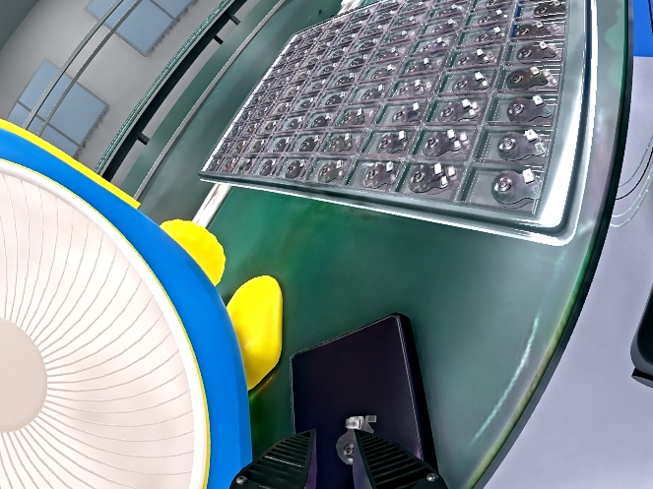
how much sideways and how much vertical for the gripper to target the small rounded plate at pixel (514,147) -> 0.100m right, 0.143m up
In the gripper's frame of reference, is the compartment tray at pixel (430,60) up or down from the jaws' axis, and how much? -> 0.240m up
Shift the hand to face the spot at pixel (355,248): how much over and up or down? -> 0.015m right, 0.090m up
The gripper must shift which way to line up with the compartment tray at pixel (430,60), left or right? -> right
Robot, how far forward along the gripper's axis is the small rounded plate at pixel (514,147) from your fingertips? -> 0.032m
How far in the gripper's pointing direction does the spot at pixel (355,248) lie beyond the fingertips? -> 0.091m
